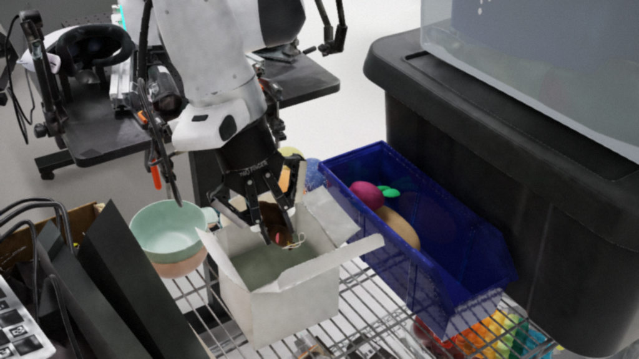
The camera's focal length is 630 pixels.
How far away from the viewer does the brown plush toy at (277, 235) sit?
32.6 in
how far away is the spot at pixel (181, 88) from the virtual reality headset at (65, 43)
10.1 in
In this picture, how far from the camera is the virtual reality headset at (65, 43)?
48.2 in
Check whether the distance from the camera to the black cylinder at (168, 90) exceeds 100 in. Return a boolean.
false
